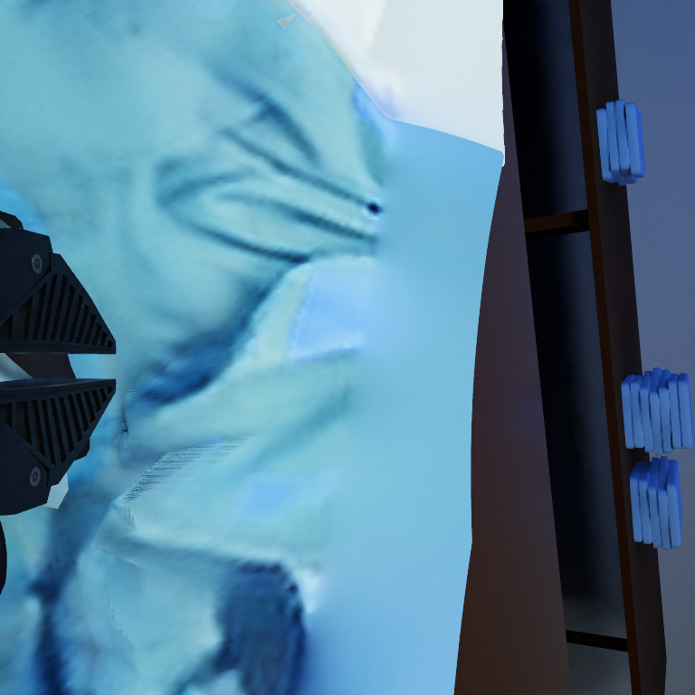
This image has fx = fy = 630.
Operator: Order the spot at (552,556) and the spot at (388,265) by distance to the camera: which is closest?
Robot: the spot at (388,265)
Operator: Order the spot at (413,528) and the spot at (248,661) by distance to the camera: which is closest?
Robot: the spot at (248,661)
Operator: Order the spot at (204,166) and the spot at (203,649) by distance to the camera: which is closest?
Robot: the spot at (203,649)
Operator: If I'm looking through this camera, how far away is the spot at (348,638)?
Robot: about 26.7 cm
Operator: Report the point-to-point distance between the spot at (552,556) and the spot at (204,166).
Robot: about 120.3 cm
Operator: Any idea how far the spot at (413,528) is from the spot at (388,265)?
Robot: about 13.6 cm
